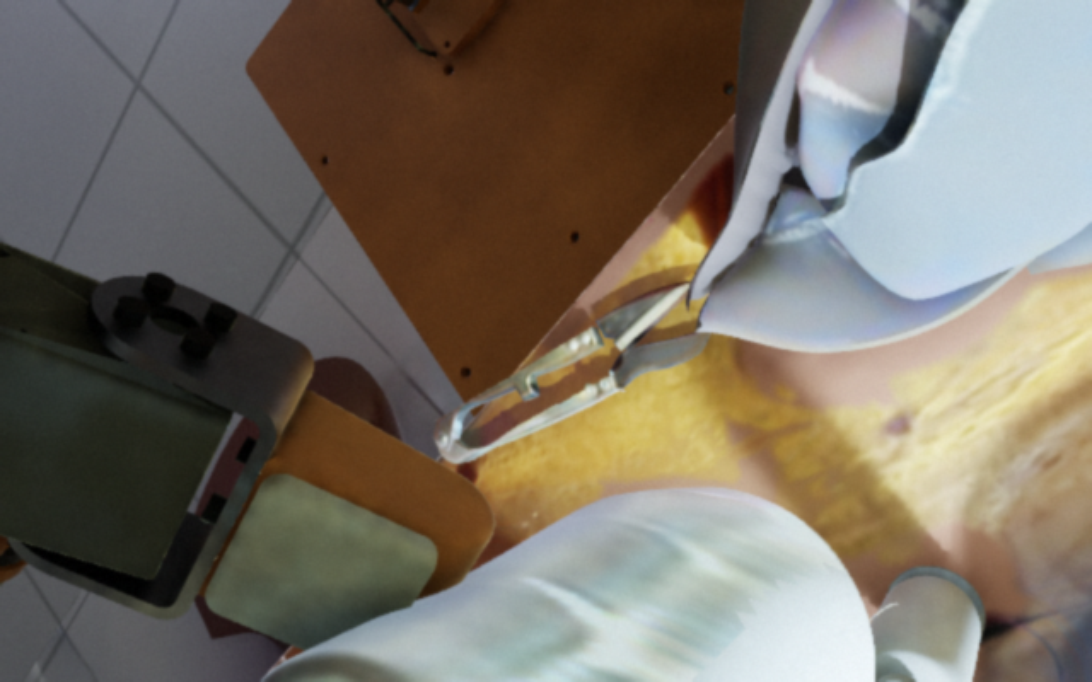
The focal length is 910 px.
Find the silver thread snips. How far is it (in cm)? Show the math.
Pixel: (654, 304)
Endpoints: (555, 347), (584, 408)
Size in the image = √((584 - 555)² + (408 - 347)²) = 68 px
True size ≈ 2.2 cm
Distance from the camera = focal length · true size / size in the image = 910 · 2.2 / 68 = 29.4 cm
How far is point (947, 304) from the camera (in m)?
0.224
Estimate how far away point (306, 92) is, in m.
0.989
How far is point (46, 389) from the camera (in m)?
0.105
